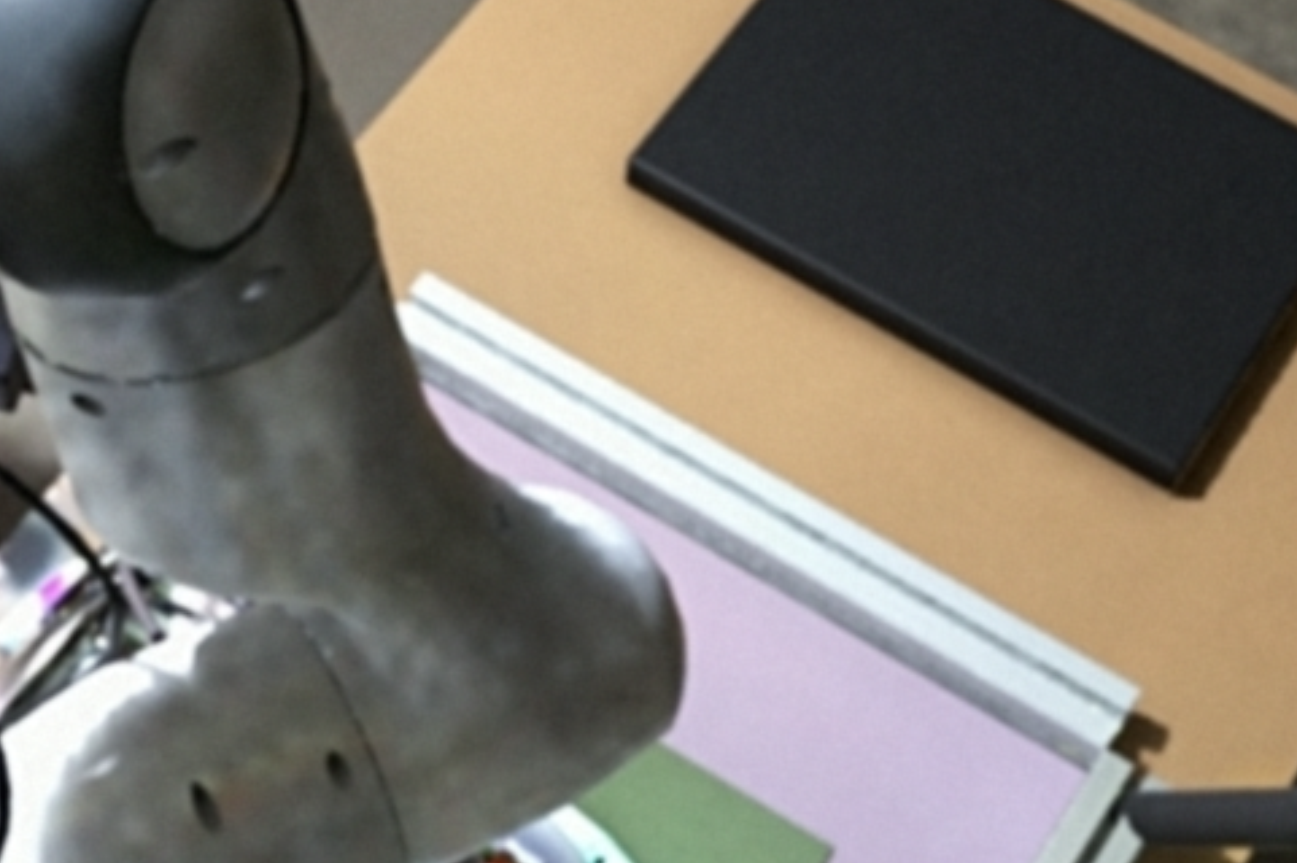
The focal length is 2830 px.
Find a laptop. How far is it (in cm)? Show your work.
Location: (961, 214)
Edge pixels: (734, 24), (1274, 331)
Size in pixels = sqrt((1274 - 734)^2 + (331 - 24)^2) = 621 px
True size: about 34.0 cm
Distance from the camera = focal length * true size / size in pixels = 2830 * 34.0 / 621 = 154.9 cm
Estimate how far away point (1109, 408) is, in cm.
147.3
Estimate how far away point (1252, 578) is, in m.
1.464
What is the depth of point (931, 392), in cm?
149.7
